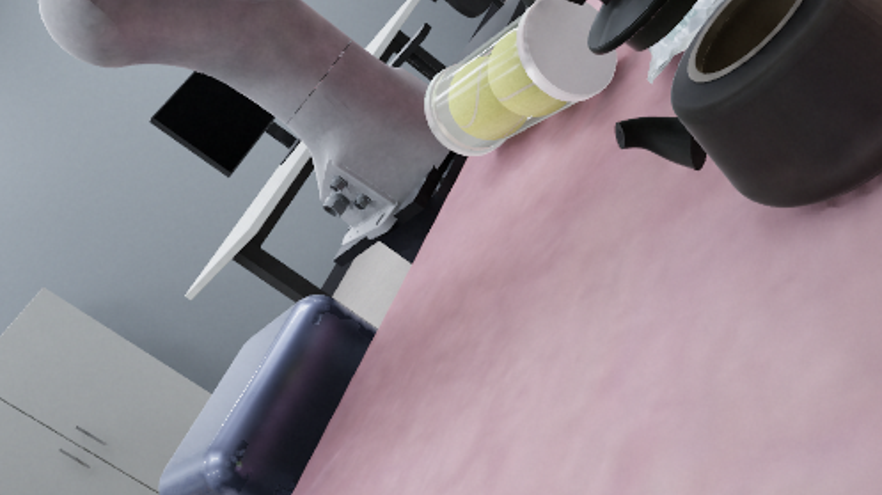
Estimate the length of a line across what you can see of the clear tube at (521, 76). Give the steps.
True span ~ 6.8 cm
Endpoints: (499, 32), (543, 118)
Apparent span = sqrt((543 - 499)**2 + (118 - 32)**2) = 97 px
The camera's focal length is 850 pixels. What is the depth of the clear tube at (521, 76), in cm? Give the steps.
Distance = focal length * true span / apparent span = 850 * 6.8 / 97 = 59.6 cm
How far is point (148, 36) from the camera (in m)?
0.758
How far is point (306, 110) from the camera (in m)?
0.819
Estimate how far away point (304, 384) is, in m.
0.789
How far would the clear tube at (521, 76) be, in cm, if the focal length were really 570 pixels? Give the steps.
Distance = focal length * true span / apparent span = 570 * 6.8 / 97 = 40.0 cm
